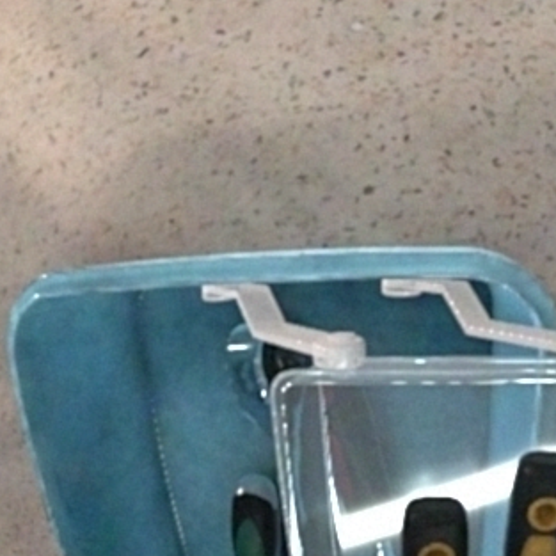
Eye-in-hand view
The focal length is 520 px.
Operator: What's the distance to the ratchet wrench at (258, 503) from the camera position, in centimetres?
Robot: 18.6 centimetres
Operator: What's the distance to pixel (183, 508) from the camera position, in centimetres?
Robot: 22.0 centimetres
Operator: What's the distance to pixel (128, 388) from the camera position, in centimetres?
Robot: 20.3 centimetres
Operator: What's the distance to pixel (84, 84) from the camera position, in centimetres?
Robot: 21.2 centimetres
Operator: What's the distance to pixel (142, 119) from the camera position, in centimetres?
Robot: 20.5 centimetres
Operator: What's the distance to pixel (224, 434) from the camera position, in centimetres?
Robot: 20.9 centimetres
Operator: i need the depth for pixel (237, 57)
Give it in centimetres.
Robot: 19.2 centimetres
